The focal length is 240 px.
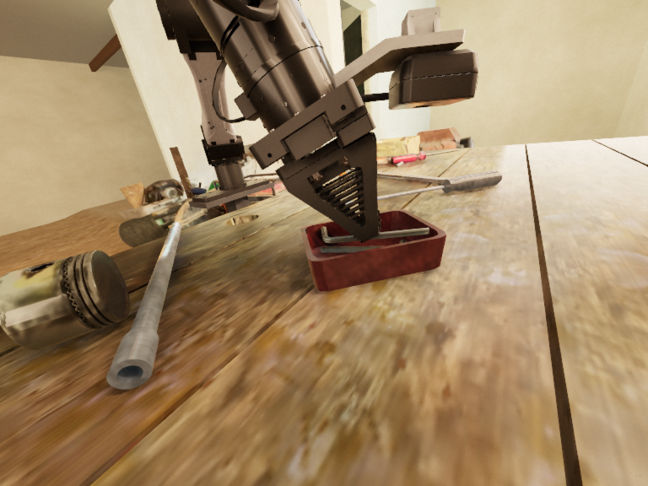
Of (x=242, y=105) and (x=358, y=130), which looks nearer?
(x=358, y=130)

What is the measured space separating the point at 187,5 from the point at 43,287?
0.363 m

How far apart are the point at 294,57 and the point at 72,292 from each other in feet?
0.636

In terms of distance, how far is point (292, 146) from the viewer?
130mm

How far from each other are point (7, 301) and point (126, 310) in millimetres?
59

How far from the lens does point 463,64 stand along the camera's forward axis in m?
0.125

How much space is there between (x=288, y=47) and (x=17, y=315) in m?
0.217

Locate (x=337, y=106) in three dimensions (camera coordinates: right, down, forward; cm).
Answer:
(0.6, -6.7, 11.9)

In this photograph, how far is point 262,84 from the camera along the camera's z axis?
0.455 ft

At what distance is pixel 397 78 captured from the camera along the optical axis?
136 millimetres

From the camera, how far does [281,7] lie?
0.415 ft

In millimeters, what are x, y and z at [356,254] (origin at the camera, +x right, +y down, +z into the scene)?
(23, 8, 174)

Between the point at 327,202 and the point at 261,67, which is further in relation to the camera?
the point at 327,202

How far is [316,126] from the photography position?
12.5 cm

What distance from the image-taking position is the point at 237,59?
0.451ft

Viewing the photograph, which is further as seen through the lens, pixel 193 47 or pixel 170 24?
pixel 193 47

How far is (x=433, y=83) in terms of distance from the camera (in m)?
0.129

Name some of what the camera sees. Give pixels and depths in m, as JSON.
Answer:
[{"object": "metal piston", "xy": [77, 294], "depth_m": 0.151}, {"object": "combination wrench", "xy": [402, 175], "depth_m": 0.508}, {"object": "long steel bar", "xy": [140, 348], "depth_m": 0.131}, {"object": "thin steel screwdriver", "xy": [482, 182], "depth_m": 0.368}]
